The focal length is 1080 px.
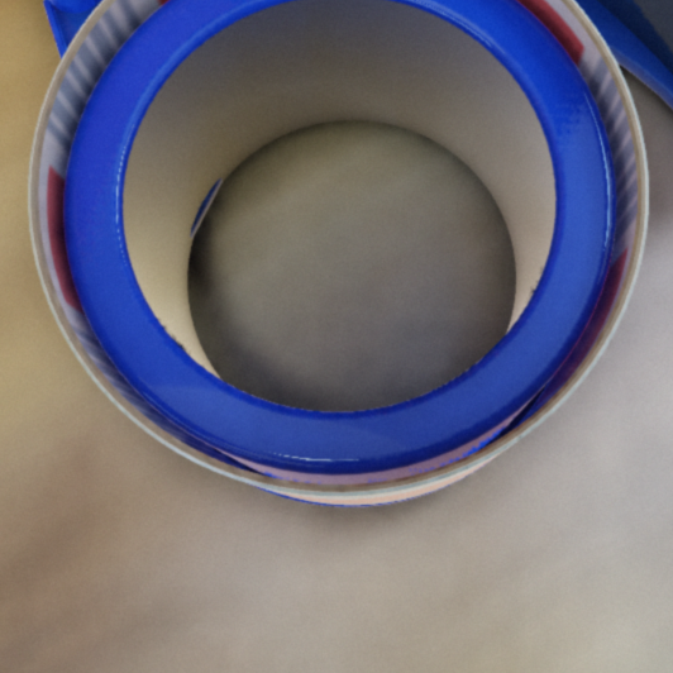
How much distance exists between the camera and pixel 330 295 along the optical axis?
0.615 ft

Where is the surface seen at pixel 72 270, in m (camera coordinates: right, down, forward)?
(-0.034, -0.009, 0.141)

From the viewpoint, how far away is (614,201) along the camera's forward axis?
0.14 m

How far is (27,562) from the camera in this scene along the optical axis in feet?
0.59

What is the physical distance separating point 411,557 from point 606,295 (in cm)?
6.0

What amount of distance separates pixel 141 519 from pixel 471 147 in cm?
8.3

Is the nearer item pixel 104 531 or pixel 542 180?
pixel 542 180

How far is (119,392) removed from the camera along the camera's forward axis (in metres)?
0.13

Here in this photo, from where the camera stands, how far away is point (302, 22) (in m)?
0.15

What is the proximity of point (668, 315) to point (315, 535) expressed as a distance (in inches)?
2.82

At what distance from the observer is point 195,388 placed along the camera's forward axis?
0.14 meters

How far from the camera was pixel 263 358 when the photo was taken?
0.19m

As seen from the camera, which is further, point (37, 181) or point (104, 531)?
point (104, 531)

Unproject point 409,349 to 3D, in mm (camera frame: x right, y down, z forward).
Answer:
(13, 2, 186)

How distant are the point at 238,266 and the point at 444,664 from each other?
0.08 m

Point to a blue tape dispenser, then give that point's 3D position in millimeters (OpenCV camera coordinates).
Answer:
(134, 185), at (-28, -21, 149)

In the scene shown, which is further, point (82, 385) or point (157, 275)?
point (82, 385)

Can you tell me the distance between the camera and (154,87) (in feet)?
0.47
